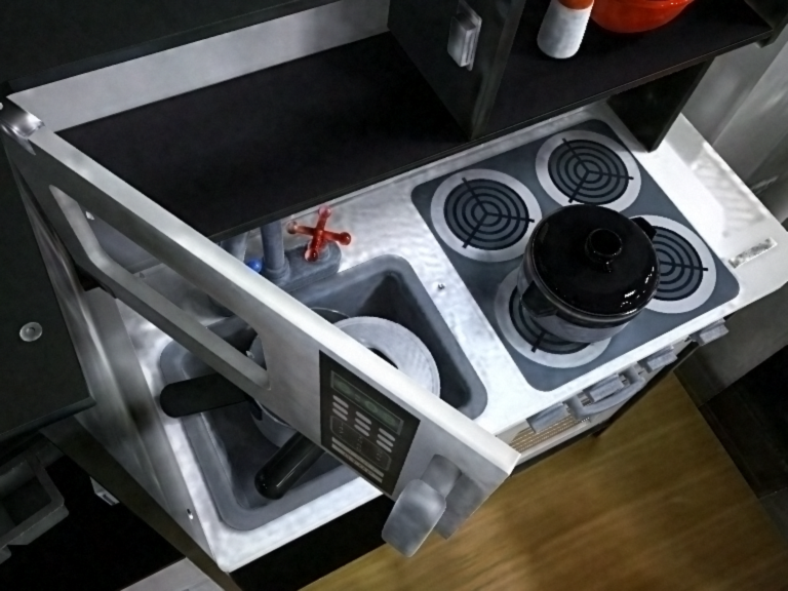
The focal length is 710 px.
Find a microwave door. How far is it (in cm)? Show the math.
Pixel: (139, 270)
Edge pixels: (47, 216), (474, 512)
Span in pixels = √((474 − 47)² + (512 − 216)²) = 520 px
Real span ≈ 27.0 cm
Depth = focal length × real span ÷ span in pixels = 710 × 27.0 ÷ 520 = 36.9 cm
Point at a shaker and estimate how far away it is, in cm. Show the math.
Pixel: (551, 38)
Edge pixels: (544, 19), (584, 32)
Span in pixels = √((584 − 544)² + (32 − 19)²) = 42 px
Real span ≈ 3.3 cm
Depth = focal length × real span ÷ span in pixels = 710 × 3.3 ÷ 42 = 55.8 cm
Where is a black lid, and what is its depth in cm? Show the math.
Pixel: (590, 278)
Edge pixels: (550, 215), (641, 306)
Span in pixels = √((641 − 550)² + (306 − 215)²) = 129 px
Real span ≈ 11.6 cm
Depth = focal length × real span ÷ span in pixels = 710 × 11.6 ÷ 129 = 63.8 cm
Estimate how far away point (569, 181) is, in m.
0.774
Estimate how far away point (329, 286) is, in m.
0.684
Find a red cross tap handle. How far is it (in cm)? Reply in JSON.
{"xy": [289, 228], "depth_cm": 64.3}
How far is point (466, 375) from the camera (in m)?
0.652
